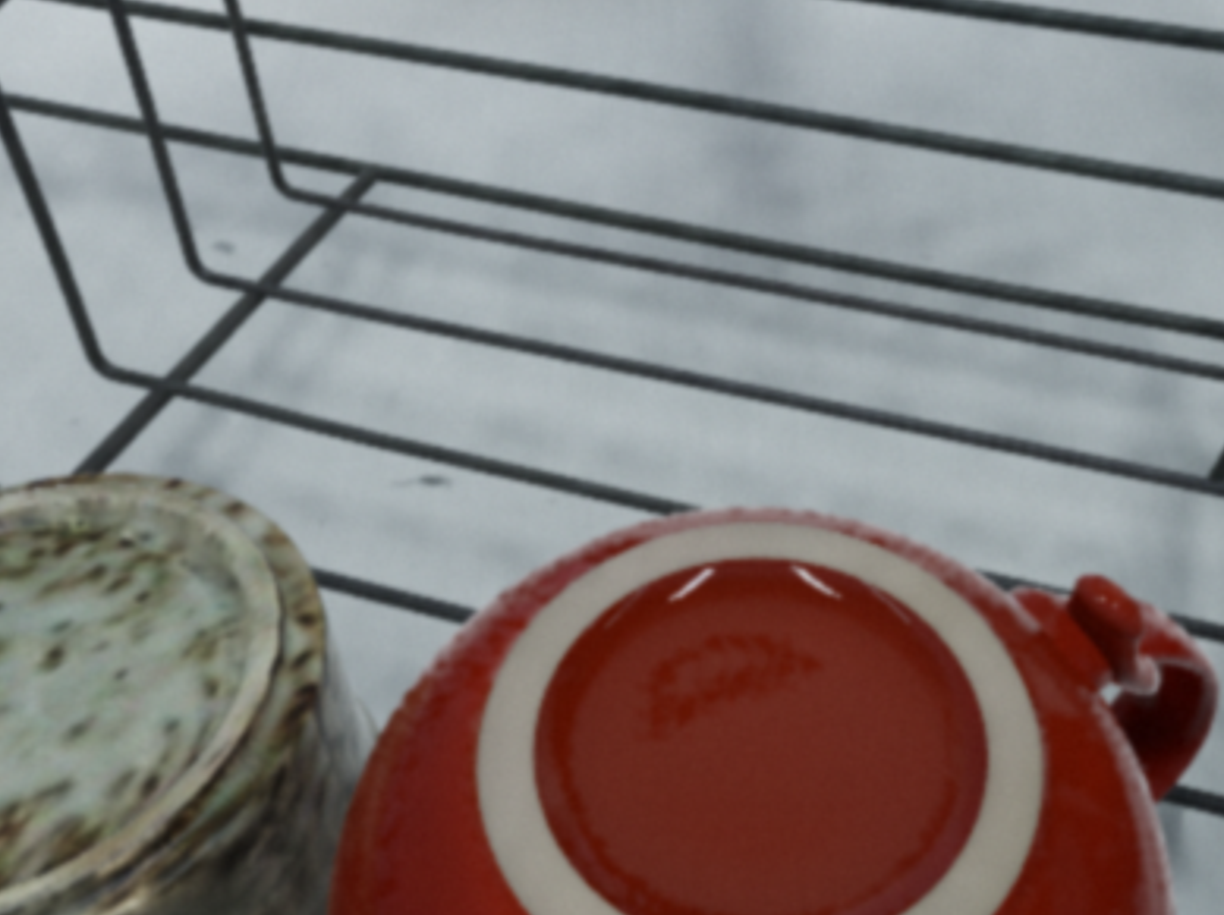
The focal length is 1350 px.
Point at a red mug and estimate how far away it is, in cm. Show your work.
Location: (829, 907)
Edges: (328, 902), (1176, 902)
Apparent size = 1176 − 328 = 848 px
Actual size ≈ 7.6 cm
Distance = focal length × actual size ÷ apparent size = 1350 × 7.6 ÷ 848 = 12.1 cm
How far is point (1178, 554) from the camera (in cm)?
25.4
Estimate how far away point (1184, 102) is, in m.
0.386
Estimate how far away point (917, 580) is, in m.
0.136
